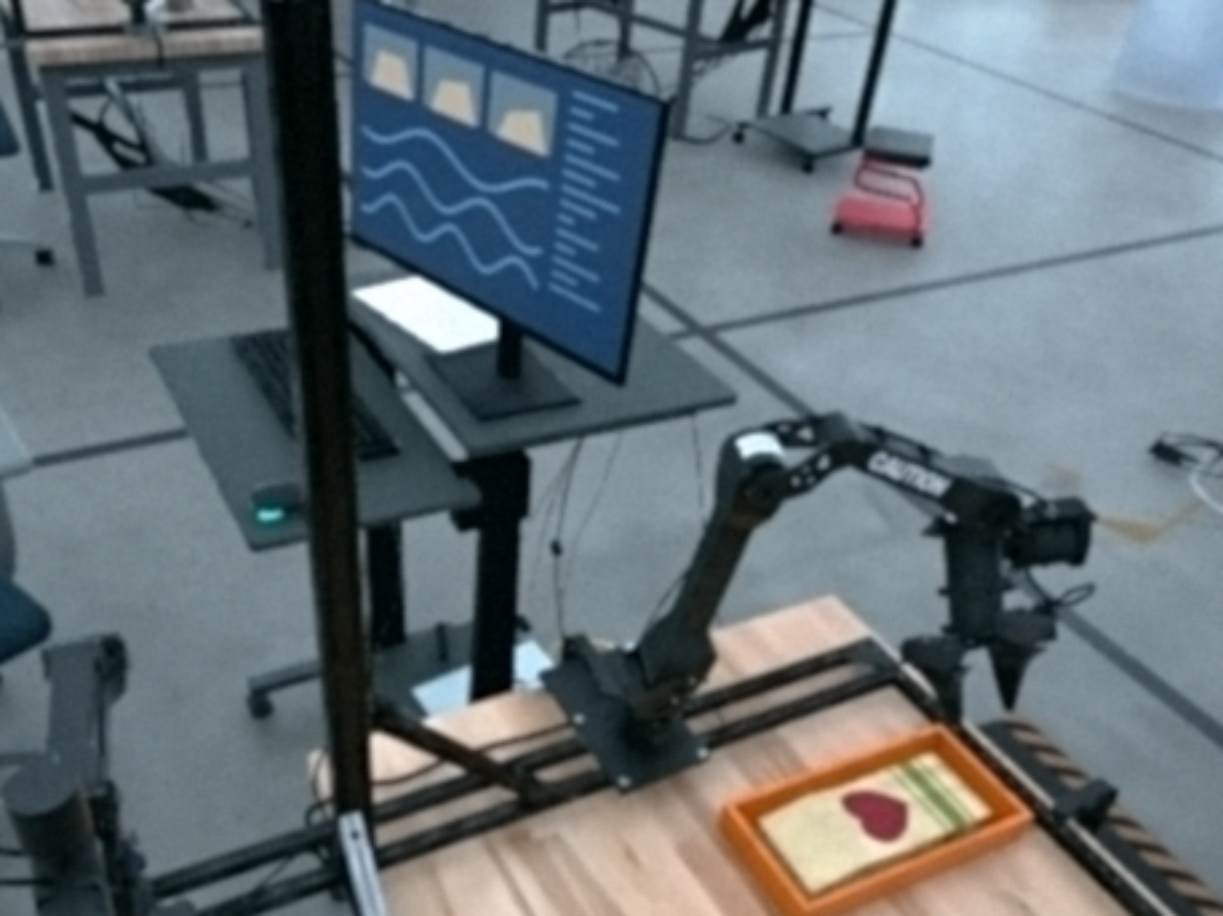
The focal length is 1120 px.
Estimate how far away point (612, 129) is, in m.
1.337
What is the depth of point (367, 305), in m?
1.914
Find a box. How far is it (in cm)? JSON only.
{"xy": [791, 898], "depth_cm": 115.0}
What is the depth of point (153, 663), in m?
2.603
